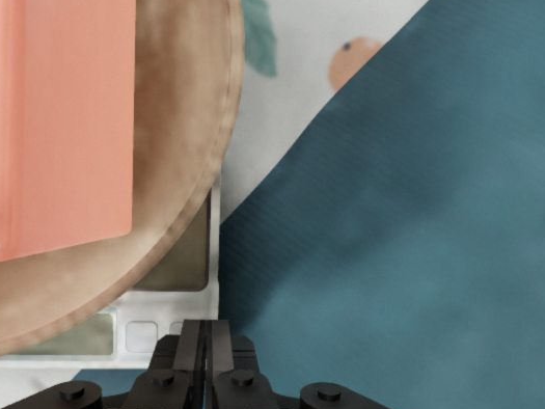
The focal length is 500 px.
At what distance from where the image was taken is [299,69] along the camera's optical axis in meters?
0.175

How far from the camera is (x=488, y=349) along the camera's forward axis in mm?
179

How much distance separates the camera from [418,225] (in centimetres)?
17.8

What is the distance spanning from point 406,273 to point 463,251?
2.2 cm

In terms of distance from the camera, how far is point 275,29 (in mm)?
174

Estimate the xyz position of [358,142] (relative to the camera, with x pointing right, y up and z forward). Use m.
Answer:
(0.029, 0.021, 0.177)

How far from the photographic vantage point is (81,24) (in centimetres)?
6.0

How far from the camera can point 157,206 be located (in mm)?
121

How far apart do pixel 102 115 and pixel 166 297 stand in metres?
0.091

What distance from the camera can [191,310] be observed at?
154 millimetres

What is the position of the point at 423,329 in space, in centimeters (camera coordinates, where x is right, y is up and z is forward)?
(5.2, -4.3, 17.6)

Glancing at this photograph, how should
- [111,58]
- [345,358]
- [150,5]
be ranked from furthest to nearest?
[345,358] → [150,5] → [111,58]

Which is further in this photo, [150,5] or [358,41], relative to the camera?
[358,41]

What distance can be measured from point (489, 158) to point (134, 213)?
0.410ft

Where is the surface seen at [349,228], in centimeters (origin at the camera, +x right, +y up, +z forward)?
(2.6, -0.8, 17.5)

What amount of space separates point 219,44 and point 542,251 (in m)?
0.139

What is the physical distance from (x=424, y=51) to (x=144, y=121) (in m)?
0.102

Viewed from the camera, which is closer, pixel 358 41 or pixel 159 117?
pixel 159 117

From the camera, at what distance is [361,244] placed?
0.175 metres

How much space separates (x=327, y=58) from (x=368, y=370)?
108 millimetres

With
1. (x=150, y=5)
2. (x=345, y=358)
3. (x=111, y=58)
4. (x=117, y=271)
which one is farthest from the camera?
(x=345, y=358)

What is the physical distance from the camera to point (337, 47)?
0.580 feet
